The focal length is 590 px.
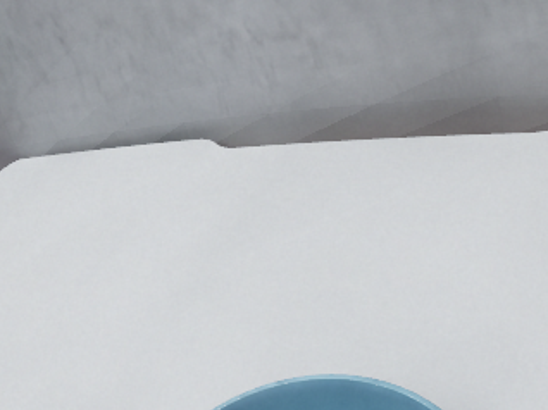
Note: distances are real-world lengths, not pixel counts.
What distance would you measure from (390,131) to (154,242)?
0.783ft

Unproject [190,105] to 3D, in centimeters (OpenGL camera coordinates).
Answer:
(-9.3, 10.8, -64.2)

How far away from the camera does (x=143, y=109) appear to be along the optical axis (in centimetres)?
67.8

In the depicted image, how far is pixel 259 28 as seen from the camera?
54.7cm

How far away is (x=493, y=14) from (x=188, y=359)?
34.9cm

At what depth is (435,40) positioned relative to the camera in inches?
18.65

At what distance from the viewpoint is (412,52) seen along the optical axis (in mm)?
490

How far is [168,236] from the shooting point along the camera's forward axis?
514 mm

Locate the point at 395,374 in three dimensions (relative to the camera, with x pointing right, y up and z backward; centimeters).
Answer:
(6.5, -9.4, -31.1)

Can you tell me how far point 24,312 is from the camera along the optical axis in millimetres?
502

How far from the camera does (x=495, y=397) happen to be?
0.901ft

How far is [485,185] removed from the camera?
1.365 ft

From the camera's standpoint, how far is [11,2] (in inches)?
26.45

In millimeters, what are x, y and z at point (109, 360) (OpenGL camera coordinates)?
(-121, -110, -408)

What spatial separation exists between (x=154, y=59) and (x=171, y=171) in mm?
125
